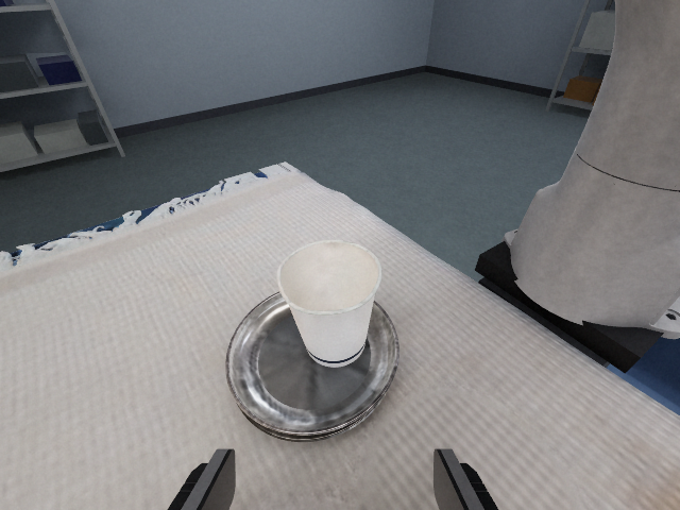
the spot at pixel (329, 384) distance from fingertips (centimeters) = 11
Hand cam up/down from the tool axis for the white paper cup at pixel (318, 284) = up
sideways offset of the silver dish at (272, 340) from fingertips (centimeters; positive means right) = -6
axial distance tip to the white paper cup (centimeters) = 14
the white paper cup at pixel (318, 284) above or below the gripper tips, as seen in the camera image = above
